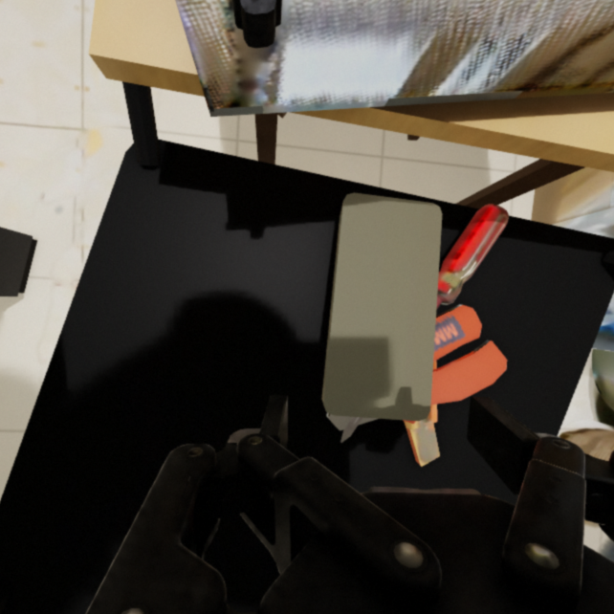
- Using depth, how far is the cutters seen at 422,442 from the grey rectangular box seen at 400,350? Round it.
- 0.11 metres.
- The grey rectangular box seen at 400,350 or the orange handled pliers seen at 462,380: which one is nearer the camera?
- The grey rectangular box.
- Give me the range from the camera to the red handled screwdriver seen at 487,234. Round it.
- 0.27 metres.
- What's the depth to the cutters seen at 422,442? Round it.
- 0.28 metres.
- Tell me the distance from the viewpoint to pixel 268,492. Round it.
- 0.10 metres.
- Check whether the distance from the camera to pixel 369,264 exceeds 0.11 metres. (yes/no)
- Yes.
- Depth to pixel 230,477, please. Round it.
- 0.10 metres.
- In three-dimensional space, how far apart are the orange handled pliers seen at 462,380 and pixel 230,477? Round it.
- 0.24 metres.
